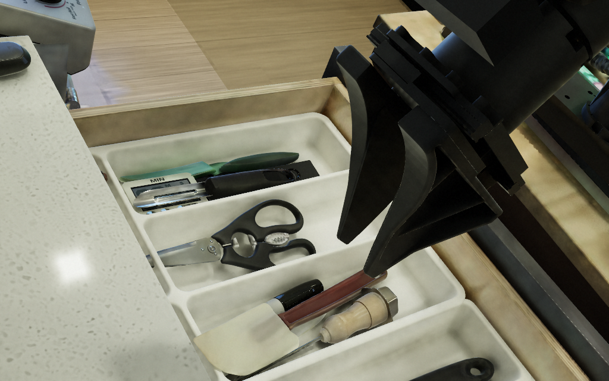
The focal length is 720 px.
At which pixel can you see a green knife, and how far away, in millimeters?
(192, 169), 762 millimeters

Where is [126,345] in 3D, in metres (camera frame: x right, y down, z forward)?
(-0.109, 0.095, 0.438)

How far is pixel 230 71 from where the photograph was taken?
2.198m

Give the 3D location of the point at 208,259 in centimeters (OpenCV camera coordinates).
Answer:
(-8.9, 6.4, 66.2)

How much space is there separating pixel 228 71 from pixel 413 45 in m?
1.898

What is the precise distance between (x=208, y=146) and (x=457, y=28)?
20.73 inches

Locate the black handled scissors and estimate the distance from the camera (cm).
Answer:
(172, 258), 64.3 cm

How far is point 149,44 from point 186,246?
162.4 cm

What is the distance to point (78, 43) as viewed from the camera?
0.654m

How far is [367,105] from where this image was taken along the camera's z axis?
1.151ft

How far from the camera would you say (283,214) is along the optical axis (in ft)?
2.527

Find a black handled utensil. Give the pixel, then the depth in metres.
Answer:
[223,183], 0.737 metres

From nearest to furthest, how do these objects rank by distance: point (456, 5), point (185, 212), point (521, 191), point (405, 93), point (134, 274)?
point (456, 5) → point (405, 93) → point (134, 274) → point (185, 212) → point (521, 191)

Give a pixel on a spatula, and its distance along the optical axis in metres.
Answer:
[250, 353], 0.594 metres

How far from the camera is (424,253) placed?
0.745m

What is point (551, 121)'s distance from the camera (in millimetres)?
749

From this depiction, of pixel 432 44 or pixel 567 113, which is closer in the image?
pixel 567 113

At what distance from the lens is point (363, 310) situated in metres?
0.679

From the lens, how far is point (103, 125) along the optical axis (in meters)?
0.688

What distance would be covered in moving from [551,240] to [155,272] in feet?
1.276

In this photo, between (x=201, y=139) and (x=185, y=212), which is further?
(x=201, y=139)
